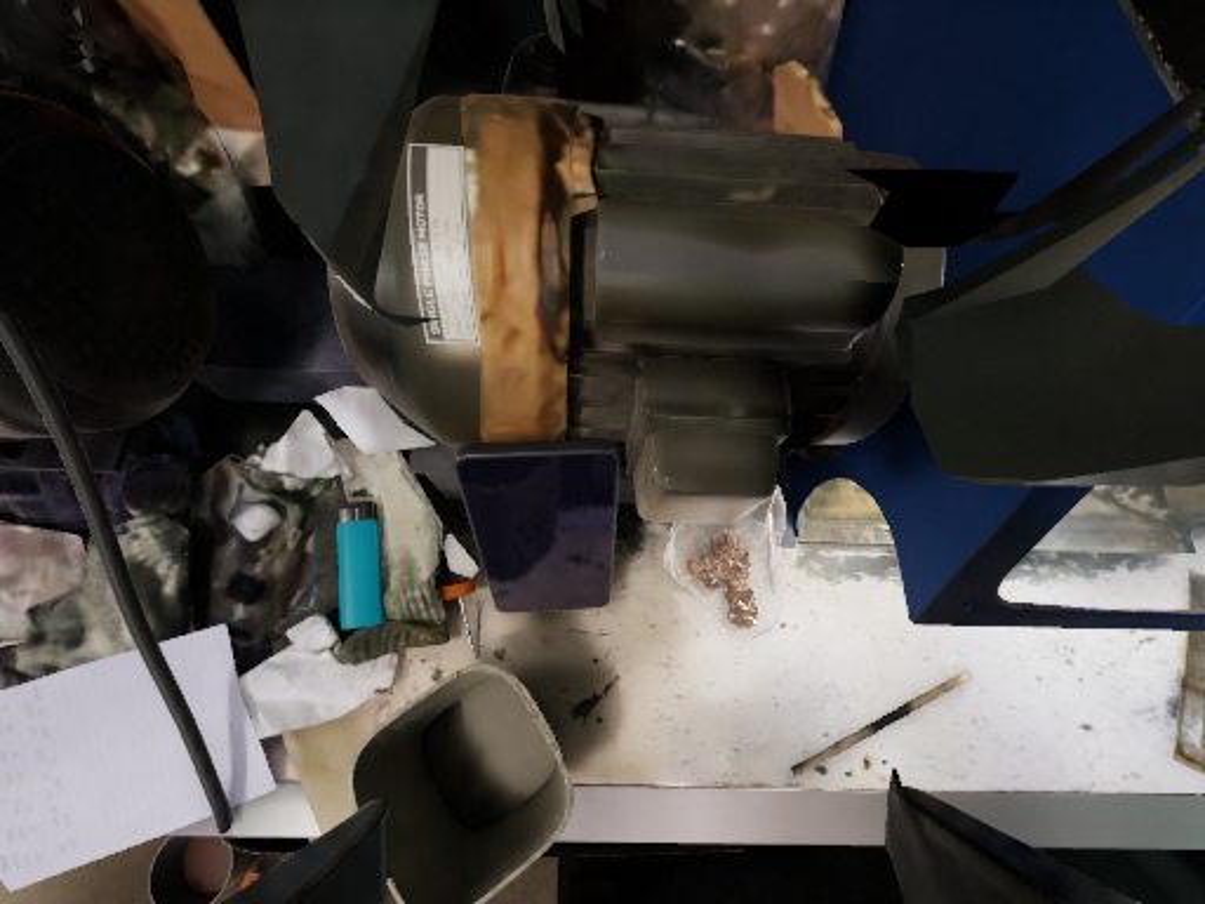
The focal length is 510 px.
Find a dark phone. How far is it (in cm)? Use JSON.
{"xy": [551, 516], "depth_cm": 28.0}
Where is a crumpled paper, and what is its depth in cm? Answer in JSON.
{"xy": [293, 462], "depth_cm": 35.4}
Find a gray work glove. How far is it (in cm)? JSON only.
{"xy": [403, 580], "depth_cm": 34.0}
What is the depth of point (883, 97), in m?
0.294
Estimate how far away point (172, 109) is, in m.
0.328
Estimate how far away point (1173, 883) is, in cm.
51.6
